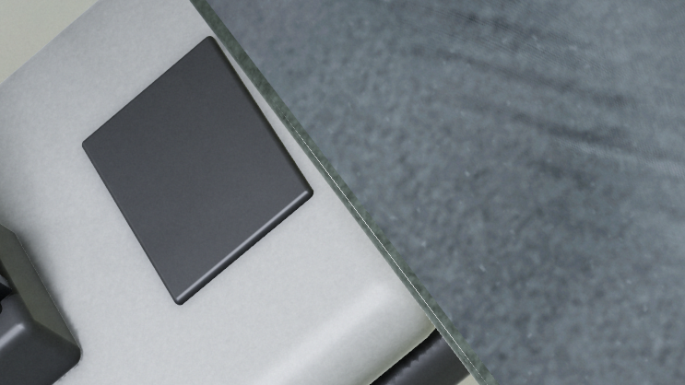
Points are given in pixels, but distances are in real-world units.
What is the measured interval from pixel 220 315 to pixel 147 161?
0.169m

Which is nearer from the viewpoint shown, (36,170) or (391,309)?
(391,309)

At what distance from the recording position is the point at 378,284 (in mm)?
2561

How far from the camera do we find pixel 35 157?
2.781m

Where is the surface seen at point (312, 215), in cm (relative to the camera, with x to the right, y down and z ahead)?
(-2.5, 1.9, 261.5)

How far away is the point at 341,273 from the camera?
258.0cm

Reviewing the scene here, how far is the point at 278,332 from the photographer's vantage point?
258.7 cm

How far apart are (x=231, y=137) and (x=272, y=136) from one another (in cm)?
4.0

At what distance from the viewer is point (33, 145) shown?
2.788m

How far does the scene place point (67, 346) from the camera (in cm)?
265.5

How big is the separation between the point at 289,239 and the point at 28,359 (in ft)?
0.783

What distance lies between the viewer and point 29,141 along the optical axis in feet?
9.157

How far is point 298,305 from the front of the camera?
101.90 inches

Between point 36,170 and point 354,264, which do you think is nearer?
point 354,264

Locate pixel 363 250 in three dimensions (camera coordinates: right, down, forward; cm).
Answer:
(1.7, 4.7, 258.0)

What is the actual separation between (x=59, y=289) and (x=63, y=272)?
0.016 metres

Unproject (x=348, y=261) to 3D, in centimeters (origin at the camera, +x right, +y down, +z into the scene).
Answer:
(0.4, 5.6, 258.1)

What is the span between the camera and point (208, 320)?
2625 mm

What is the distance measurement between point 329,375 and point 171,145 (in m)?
0.265

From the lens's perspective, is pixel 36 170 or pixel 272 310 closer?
pixel 272 310

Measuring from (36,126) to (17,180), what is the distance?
0.170 ft
